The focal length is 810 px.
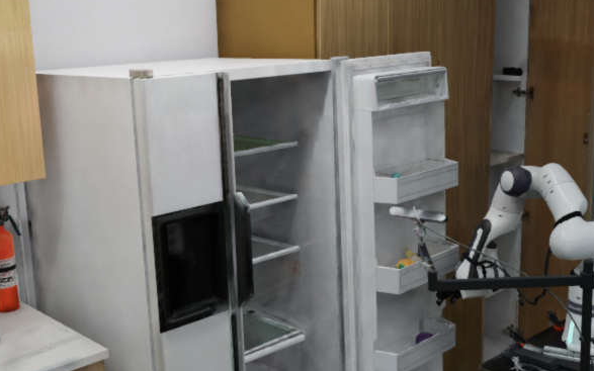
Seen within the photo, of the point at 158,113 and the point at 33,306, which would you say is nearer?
the point at 158,113

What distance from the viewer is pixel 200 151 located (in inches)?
95.36

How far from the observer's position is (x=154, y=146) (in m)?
2.304

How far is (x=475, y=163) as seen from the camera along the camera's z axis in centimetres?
375.5

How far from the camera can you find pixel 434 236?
10.666ft

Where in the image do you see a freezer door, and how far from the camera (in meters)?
(194, 319), 2.484 meters

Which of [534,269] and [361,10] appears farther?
[534,269]

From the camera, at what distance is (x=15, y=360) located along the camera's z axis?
2.418 meters

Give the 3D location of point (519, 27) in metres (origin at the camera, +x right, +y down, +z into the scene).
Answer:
(1.092, -0.774, 3.972)

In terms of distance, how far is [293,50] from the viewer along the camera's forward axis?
3.056 m

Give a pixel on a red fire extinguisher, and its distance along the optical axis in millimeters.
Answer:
[4, 239], 2748 millimeters

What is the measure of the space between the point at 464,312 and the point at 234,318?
5.378 feet

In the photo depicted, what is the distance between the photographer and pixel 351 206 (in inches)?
115.10

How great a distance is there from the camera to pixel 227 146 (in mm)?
2490

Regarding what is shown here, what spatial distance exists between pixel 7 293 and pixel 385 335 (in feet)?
4.615

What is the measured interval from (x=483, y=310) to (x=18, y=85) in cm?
250.8

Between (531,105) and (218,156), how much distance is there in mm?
2083

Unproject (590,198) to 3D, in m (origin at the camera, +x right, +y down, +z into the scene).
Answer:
(1.389, 0.062, 3.829)
